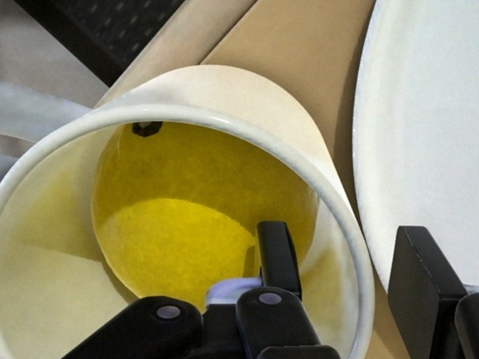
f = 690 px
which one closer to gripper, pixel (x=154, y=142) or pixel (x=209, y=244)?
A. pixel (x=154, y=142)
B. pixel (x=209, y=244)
B.
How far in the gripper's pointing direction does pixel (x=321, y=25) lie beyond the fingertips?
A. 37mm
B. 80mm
B.
